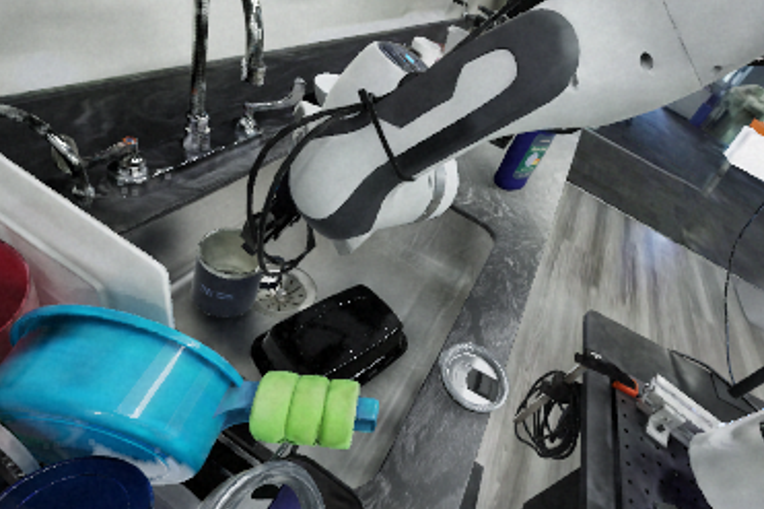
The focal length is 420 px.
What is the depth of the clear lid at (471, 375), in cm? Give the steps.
Real span: about 8.8 cm
Edges: (456, 344), (490, 412)
Span in pixels = sqrt((490 - 456)^2 + (412 - 344)^2) = 76 px
Depth = focal length * real span / span in pixels = 420 * 8.8 / 76 = 48.6 cm
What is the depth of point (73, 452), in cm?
19.8
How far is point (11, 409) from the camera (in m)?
0.170
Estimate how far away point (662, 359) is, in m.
0.779
